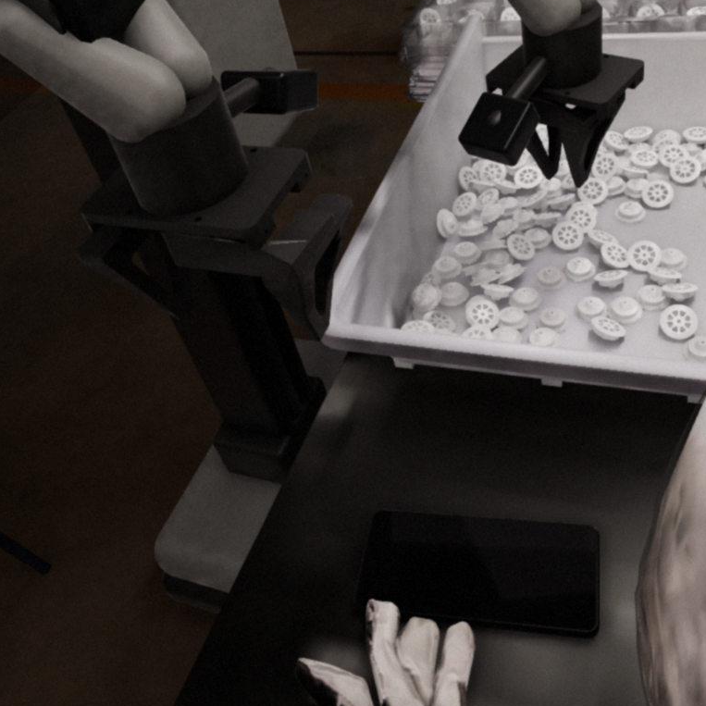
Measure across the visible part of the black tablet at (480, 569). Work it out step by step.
Physical size ≈ 15.5 cm
Opposite edges: (362, 557), (599, 582)
Size in the image = √((599 − 362)² + (582 − 557)²) = 238 px
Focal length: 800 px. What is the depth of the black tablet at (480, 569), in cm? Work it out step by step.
Depth = focal length × physical size / size in the image = 800 × 15.5 / 238 = 52.1 cm
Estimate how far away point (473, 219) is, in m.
0.79
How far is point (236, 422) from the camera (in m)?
1.21
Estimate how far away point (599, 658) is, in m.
0.48
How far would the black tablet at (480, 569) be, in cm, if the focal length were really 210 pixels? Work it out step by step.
Depth = focal length × physical size / size in the image = 210 × 15.5 / 238 = 13.7 cm
